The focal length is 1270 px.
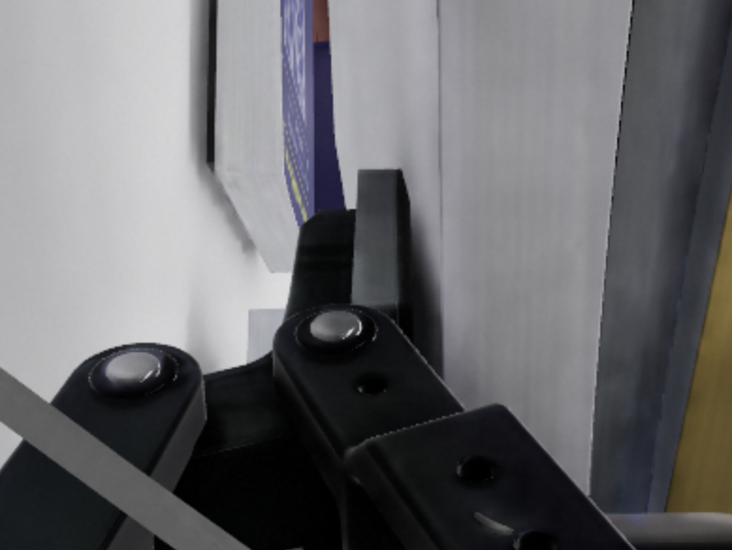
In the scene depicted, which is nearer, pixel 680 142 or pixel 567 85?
pixel 567 85

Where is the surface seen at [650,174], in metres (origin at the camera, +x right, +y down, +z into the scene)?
(0.032, -0.011, 0.140)

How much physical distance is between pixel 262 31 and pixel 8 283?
30.9 centimetres

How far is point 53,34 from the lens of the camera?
14.35 inches

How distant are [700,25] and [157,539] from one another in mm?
75

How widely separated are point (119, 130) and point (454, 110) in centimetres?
34.2

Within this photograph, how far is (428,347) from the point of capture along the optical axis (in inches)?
5.58

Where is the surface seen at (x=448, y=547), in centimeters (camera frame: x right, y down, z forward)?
(0.6, 1.8, 8.7)

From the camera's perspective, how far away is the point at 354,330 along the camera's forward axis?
11.9cm

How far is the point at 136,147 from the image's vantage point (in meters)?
0.469

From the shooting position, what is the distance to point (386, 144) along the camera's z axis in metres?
0.179

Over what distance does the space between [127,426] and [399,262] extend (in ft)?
0.127

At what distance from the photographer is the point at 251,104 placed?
59.6 centimetres

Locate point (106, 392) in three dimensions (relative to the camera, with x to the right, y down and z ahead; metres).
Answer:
(-0.023, 0.010, 0.113)

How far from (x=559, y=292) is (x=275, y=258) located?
633mm

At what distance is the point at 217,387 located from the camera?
0.123 meters

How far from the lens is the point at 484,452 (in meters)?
0.096

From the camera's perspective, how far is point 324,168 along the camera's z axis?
181.3cm

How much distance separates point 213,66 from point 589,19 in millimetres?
531
